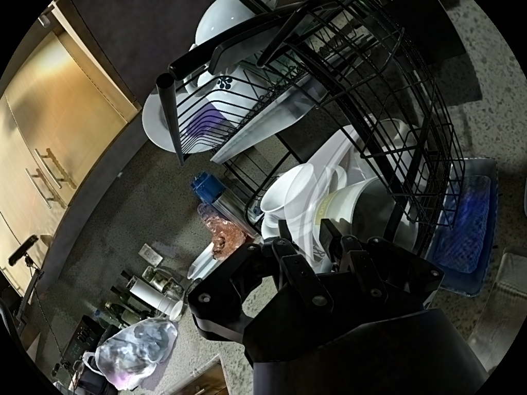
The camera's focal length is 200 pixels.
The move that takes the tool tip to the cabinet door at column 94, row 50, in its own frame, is 31.3 centimeters to the left, 25.7 centimeters up and 8.4 centimeters forward.
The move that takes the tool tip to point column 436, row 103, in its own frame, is 21.7 centimeters to the right, 15.2 centimeters up and 6.5 centimeters forward.
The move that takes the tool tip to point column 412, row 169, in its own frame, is 12.1 centimeters to the right, 5.5 centimeters up and 1.3 centimeters forward.
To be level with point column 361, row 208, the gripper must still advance 8.9 centimeters.
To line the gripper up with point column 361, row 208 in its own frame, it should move 10.5 centimeters to the right and 1.4 centimeters down.
